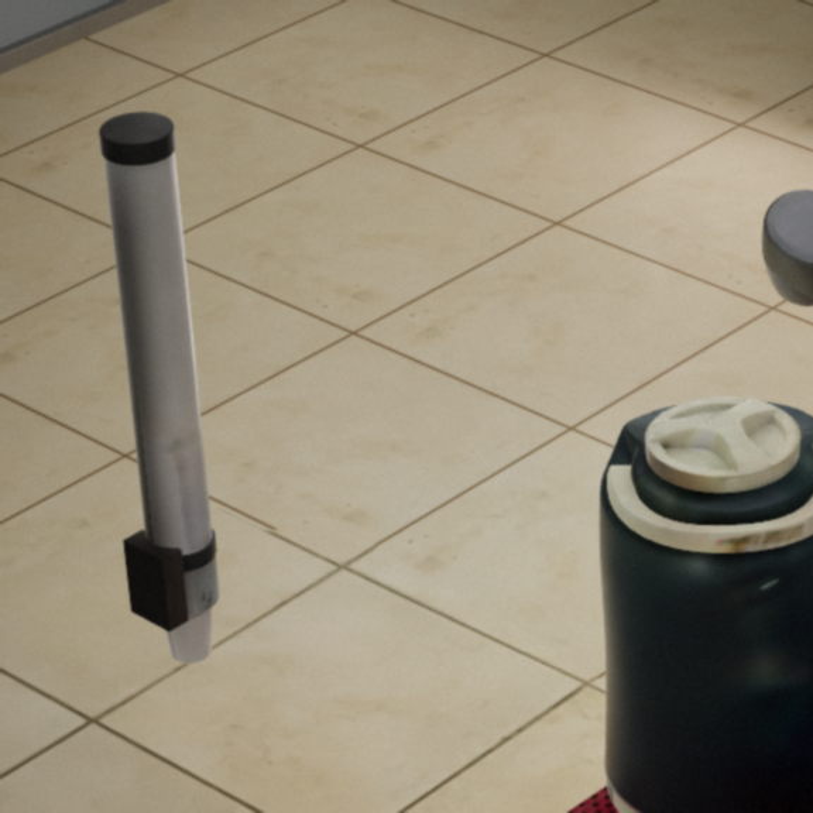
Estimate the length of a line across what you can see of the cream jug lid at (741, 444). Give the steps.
Physical size ≈ 14.4 cm
Edge pixels: (645, 444), (800, 444)
Size in the image = 800 − 645 = 155 px
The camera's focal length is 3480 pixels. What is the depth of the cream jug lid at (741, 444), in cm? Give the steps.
Depth = focal length × physical size / size in the image = 3480 × 14.4 / 155 = 323.3 cm
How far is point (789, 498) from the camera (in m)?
3.216
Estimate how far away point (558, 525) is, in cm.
534.8
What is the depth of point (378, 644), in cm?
508.2
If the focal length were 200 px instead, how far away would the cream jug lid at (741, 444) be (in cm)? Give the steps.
Depth = focal length × physical size / size in the image = 200 × 14.4 / 155 = 18.6 cm
